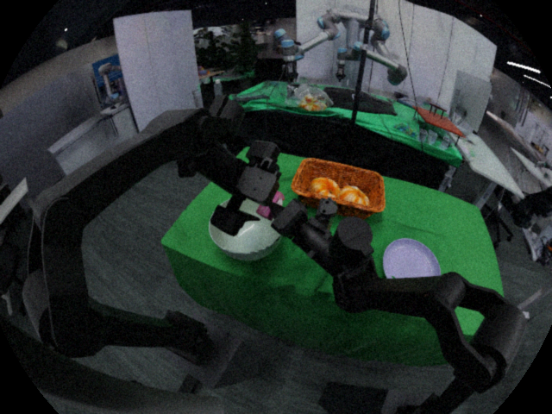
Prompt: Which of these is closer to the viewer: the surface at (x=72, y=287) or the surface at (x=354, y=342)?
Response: The surface at (x=72, y=287)

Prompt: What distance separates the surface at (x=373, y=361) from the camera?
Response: Approximately 32.1 inches

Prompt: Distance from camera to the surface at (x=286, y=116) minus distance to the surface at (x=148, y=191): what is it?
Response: Approximately -31.7 inches

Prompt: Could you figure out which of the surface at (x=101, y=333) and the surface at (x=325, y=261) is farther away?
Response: The surface at (x=325, y=261)

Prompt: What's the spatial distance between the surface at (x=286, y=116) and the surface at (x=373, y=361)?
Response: Approximately 57.3 inches

